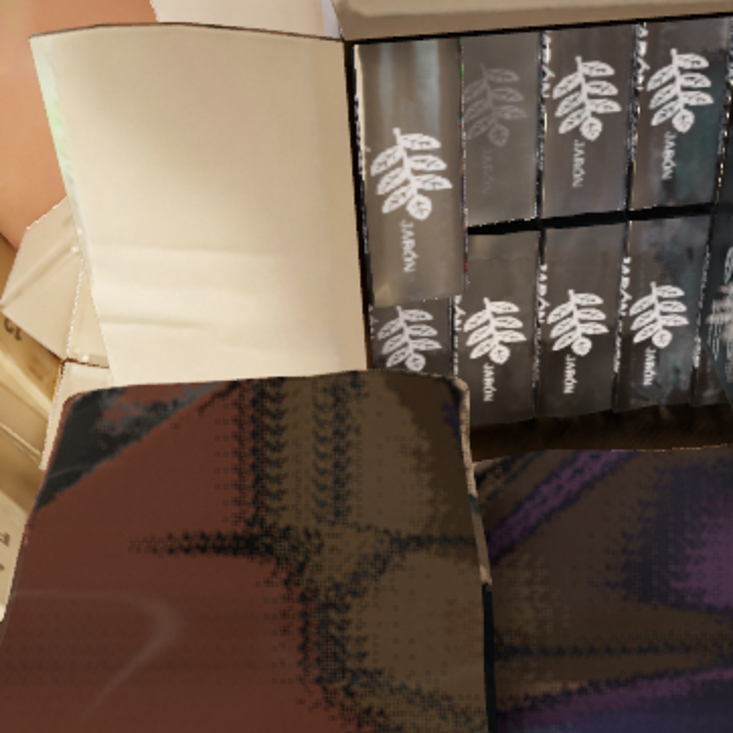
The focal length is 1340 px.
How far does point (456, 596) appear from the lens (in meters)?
0.096

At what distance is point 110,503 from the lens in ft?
0.347

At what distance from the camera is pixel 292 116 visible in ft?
1.349

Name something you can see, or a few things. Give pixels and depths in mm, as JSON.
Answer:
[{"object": "black soap bar", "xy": [657, 280], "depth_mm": 551}]

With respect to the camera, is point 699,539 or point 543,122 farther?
point 543,122

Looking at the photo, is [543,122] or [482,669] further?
[543,122]

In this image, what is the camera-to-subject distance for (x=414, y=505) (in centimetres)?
10.4

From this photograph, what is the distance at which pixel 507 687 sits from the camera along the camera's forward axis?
0.334ft

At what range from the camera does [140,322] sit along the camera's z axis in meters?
0.472

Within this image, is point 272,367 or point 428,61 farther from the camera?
point 272,367

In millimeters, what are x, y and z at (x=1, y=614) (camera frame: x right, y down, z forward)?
(-360, 245, 1353)

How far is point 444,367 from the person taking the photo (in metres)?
0.569

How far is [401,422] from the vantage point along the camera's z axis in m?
0.111

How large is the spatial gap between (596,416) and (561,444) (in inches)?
1.02

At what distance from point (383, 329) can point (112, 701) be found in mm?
465

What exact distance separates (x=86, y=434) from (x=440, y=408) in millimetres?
29

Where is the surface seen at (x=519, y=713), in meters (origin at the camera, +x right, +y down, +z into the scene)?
(0.011, 0.026, 0.100)

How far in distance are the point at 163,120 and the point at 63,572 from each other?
1.100ft
